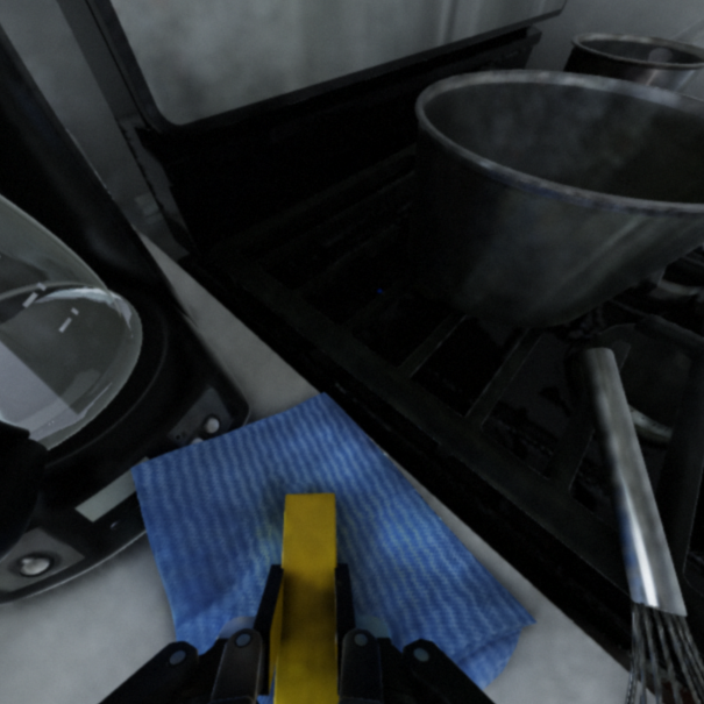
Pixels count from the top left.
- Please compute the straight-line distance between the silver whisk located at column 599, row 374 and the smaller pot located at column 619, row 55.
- 55.5 cm
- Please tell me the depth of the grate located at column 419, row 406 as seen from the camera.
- 17.3 cm
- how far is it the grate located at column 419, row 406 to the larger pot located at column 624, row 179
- 24.4 cm
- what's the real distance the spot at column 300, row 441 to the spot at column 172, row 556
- 8.8 cm
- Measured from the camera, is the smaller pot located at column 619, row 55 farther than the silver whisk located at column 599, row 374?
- Yes
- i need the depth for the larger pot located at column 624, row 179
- 24.7 cm
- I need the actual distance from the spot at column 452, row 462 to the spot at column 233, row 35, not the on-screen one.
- 32.8 cm
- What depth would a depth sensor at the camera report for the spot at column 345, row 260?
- 24.6 cm
